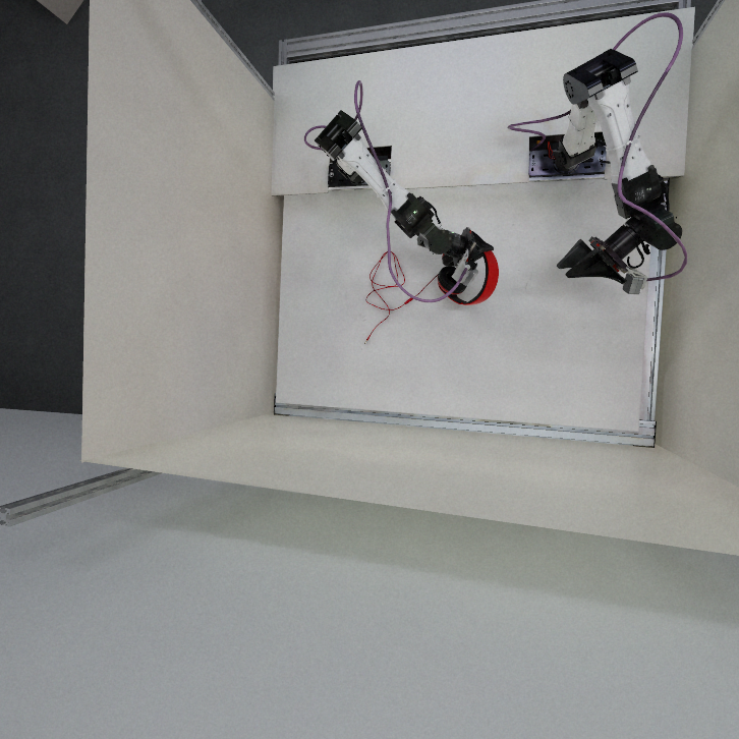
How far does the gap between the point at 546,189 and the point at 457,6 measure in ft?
4.58

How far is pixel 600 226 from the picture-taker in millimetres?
1302

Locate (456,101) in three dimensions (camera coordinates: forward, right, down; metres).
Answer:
(1.385, 0.261, -0.805)

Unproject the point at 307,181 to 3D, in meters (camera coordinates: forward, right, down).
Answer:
(1.510, -0.201, -0.615)

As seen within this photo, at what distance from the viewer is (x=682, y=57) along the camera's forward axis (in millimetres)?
1234

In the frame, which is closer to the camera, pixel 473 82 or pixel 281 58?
pixel 473 82

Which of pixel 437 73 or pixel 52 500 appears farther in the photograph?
pixel 437 73

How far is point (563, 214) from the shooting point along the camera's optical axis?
1325 mm

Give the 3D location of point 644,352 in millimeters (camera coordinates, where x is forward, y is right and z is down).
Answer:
(1296, 775, -48)

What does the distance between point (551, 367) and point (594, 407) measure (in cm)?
16.3

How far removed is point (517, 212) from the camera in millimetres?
1356

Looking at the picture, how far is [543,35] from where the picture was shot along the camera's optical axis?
1320 millimetres

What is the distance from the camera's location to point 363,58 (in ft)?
4.77

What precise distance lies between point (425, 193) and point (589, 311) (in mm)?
600

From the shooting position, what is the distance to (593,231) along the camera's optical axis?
130.6 cm

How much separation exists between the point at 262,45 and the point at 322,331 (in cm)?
180.2

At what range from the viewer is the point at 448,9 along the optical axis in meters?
2.13

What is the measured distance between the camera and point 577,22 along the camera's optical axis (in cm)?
134.9

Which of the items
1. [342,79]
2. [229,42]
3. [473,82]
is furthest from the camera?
[342,79]

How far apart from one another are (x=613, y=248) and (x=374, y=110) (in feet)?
2.87

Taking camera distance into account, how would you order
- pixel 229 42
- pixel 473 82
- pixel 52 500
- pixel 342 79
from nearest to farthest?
pixel 52 500
pixel 229 42
pixel 473 82
pixel 342 79

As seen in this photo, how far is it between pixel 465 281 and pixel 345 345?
51.2 cm

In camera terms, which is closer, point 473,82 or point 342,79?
point 473,82
